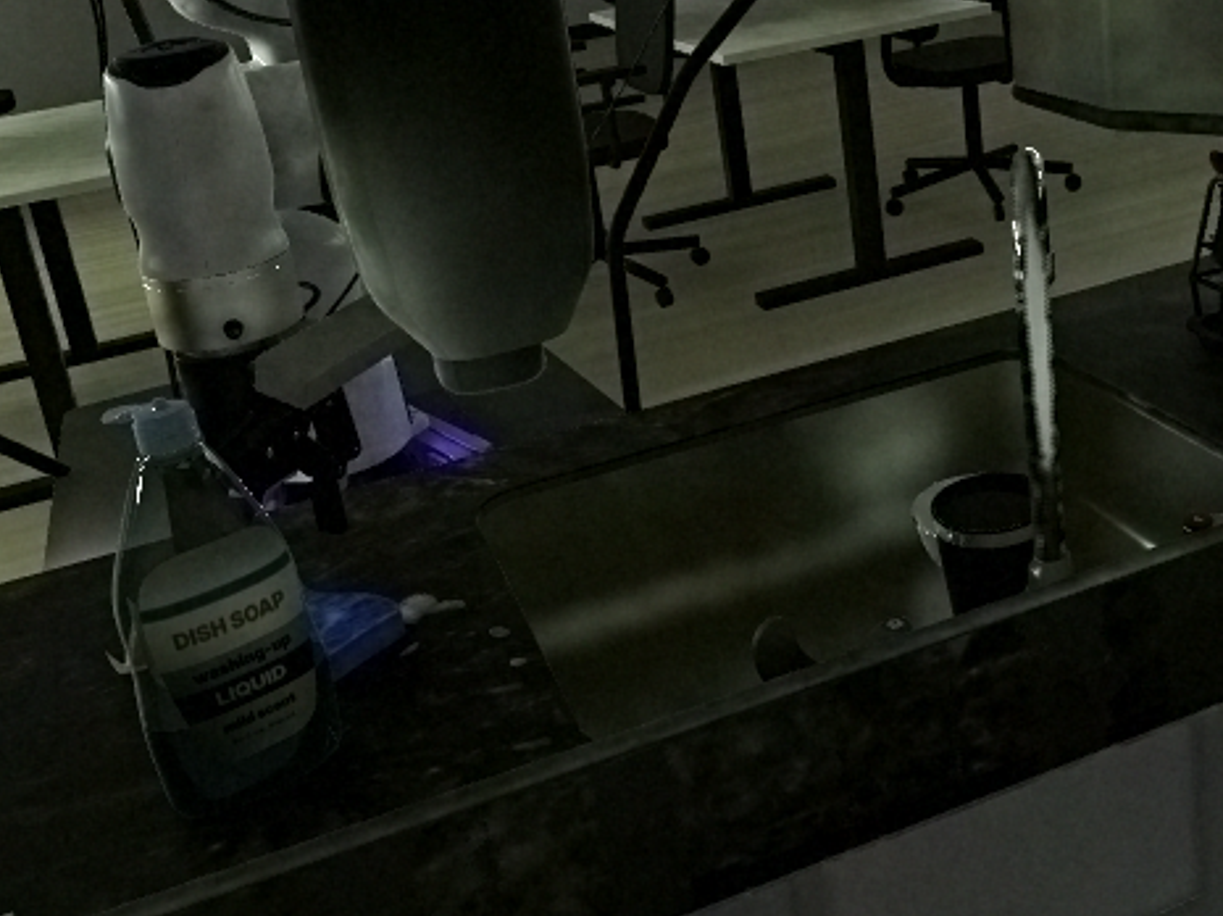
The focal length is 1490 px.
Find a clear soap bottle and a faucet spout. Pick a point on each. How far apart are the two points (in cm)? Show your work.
Clear soap bottle: pixel (245, 696), depth ≈ 83.2 cm
Faucet spout: pixel (1024, 254), depth ≈ 80.1 cm
Offset in the image plane ≈ 49.6 cm
Depth offset = 83.2 − 80.1 = 3.1 cm
Distance = √(offset in the image plane² + depth offset²) = √(49.6² + 3.1²) = 49.7 cm
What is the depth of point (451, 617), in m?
1.02
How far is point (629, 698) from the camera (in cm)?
115.7
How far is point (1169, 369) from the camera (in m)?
1.27
